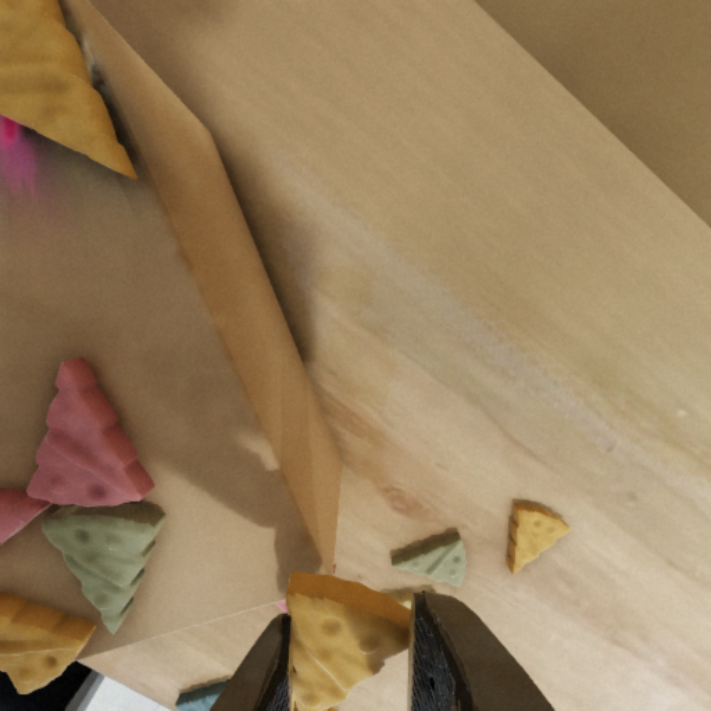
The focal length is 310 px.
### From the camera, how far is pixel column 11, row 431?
4.2 inches

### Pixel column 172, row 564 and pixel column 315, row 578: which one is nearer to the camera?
Pixel column 315, row 578

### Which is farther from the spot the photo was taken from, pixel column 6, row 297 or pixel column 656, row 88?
Pixel column 656, row 88

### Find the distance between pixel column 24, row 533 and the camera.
4.5 inches

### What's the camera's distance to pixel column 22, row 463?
4.3 inches

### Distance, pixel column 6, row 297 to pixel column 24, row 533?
3.4 inches

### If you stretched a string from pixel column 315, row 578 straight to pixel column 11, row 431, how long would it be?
4.5 inches

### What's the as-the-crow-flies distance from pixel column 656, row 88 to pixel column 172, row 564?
11.1 inches

